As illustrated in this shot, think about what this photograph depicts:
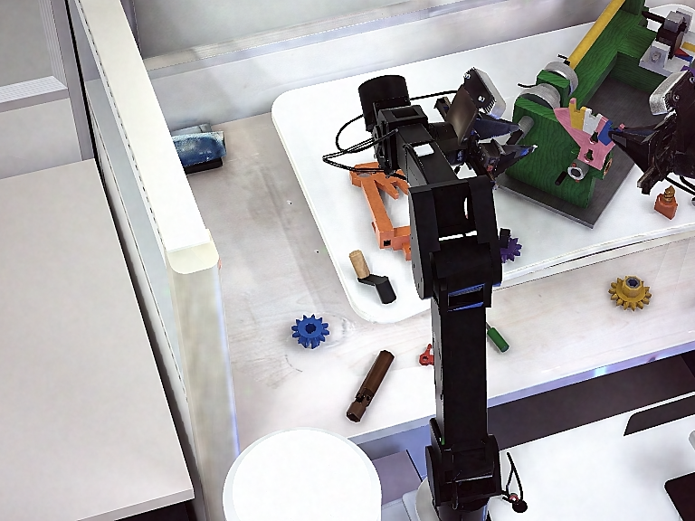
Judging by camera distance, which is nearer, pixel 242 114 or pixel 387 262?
pixel 387 262

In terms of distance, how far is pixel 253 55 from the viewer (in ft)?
6.650

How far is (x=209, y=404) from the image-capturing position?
154.8 centimetres

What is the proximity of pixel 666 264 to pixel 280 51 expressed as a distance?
2.109 feet

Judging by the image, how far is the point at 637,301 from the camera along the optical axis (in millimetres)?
1886

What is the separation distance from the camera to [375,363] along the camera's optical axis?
1812 millimetres

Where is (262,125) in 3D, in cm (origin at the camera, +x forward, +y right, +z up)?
(211.2, -13.0, 20.8)

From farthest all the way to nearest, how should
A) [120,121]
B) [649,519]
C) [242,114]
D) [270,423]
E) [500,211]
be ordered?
[242,114]
[500,211]
[270,423]
[649,519]
[120,121]

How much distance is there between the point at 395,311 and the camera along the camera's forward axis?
1816mm

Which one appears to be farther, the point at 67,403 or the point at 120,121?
the point at 67,403

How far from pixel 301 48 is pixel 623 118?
48.8 centimetres

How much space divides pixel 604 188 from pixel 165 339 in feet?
2.164

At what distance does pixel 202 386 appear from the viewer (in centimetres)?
151.8

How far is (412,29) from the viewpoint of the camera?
6.868 feet

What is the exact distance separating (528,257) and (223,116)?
21.21 inches

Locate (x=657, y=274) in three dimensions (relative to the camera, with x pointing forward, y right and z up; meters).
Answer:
(1.933, 0.436, -0.020)

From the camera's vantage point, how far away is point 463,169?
197.9 cm

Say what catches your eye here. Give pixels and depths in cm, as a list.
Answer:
- brown cylindrical shaft (381, 372): 180.0 cm
- pink flared plate (573, 124): 175.6 cm
- crank (385, 296): 180.7 cm
- yellow gear (627, 297): 189.0 cm
